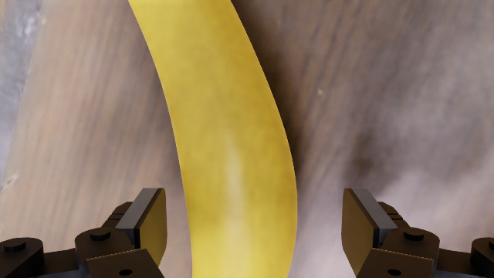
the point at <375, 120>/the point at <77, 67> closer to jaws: The point at <375, 120>
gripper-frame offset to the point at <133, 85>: 5 centimeters left / 4 centimeters up / 4 centimeters forward
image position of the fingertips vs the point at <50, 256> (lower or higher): Higher
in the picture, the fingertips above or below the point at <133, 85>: Below
